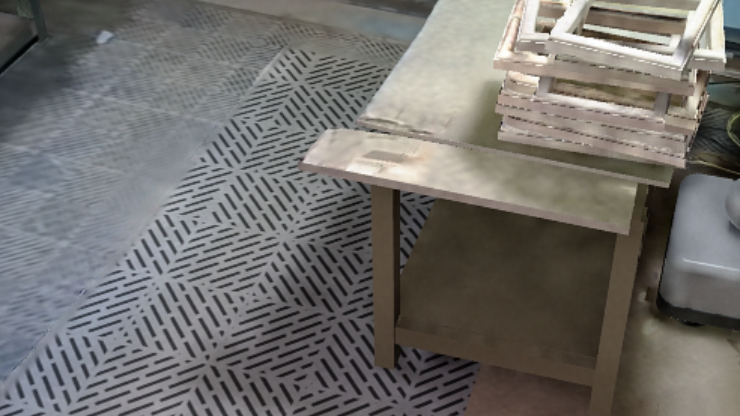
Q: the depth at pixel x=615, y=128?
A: 2.76 meters.
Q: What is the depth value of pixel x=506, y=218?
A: 3.58 meters.
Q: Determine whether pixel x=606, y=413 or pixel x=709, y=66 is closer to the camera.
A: Pixel x=709, y=66.
